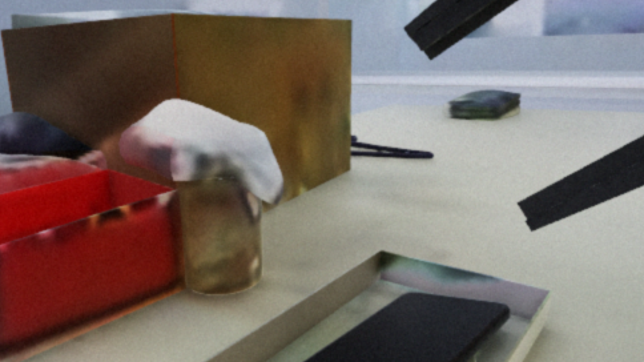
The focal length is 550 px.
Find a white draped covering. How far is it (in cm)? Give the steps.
Pixel: (162, 136)
Edge pixels: (133, 124), (281, 174)
Apparent size = √((281 - 133)² + (174 - 124)²) = 156 px
True size ≈ 13.2 cm
Depth = focal length × true size / apparent size = 550 × 13.2 / 156 = 46.5 cm
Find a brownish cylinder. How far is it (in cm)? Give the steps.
Pixel: (213, 248)
Edge pixels: (182, 239), (261, 232)
Apparent size = √((261 - 182)² + (239 - 232)²) = 79 px
True size ≈ 6.7 cm
Depth = focal length × true size / apparent size = 550 × 6.7 / 79 = 46.6 cm
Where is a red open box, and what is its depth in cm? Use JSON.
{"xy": [104, 249], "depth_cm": 41.1}
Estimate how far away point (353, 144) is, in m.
1.129
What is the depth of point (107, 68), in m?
0.580
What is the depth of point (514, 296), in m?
0.415
